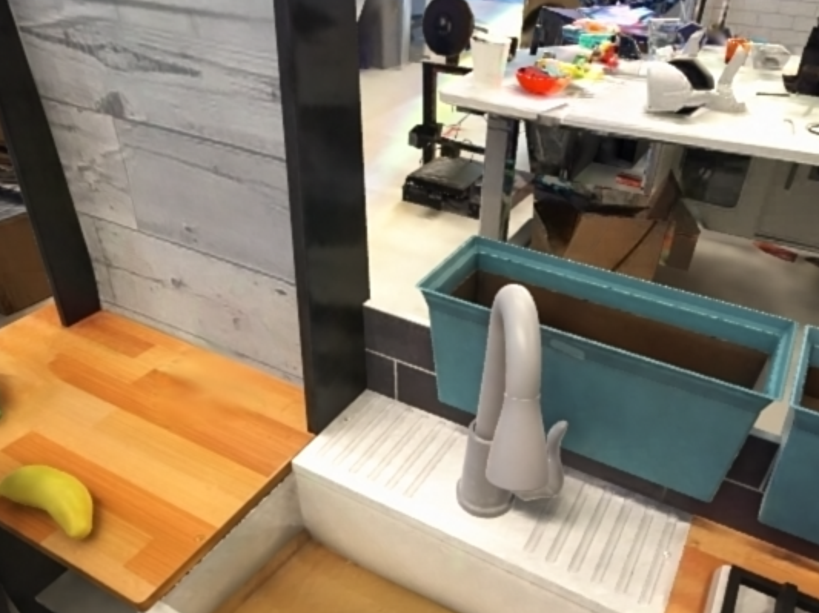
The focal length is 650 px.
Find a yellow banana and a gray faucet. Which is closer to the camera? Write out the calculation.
Yellow banana: at (77, 510), depth ~ 48.8 cm
Gray faucet: at (515, 426), depth ~ 36.9 cm
Compare the depths: 36.9 < 48.8
Closer: gray faucet
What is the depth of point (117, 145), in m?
0.598
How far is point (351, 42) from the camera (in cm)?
46.4
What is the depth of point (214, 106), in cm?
51.7
